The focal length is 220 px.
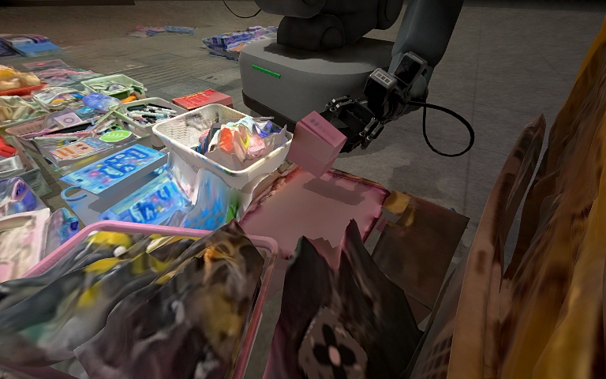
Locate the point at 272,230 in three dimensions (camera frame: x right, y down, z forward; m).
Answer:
(-0.045, 0.060, 0.328)

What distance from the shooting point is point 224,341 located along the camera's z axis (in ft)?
0.646

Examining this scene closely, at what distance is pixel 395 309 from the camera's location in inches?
10.41

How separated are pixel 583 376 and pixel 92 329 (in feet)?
1.079

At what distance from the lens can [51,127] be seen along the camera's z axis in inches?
30.34

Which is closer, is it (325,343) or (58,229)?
(325,343)

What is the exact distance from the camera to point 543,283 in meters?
0.134

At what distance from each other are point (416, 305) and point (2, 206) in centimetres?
78.1

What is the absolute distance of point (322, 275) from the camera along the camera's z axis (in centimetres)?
25.8

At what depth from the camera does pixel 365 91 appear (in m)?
0.377

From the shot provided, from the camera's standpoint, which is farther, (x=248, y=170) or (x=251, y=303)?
(x=248, y=170)

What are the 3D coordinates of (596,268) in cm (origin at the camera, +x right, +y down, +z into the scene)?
(12.9, 3.5, 9.8)

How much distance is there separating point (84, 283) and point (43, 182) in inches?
22.44

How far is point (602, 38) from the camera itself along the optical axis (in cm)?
22.2

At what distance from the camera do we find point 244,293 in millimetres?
229

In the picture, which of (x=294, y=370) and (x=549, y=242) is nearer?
(x=549, y=242)

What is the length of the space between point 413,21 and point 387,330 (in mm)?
556
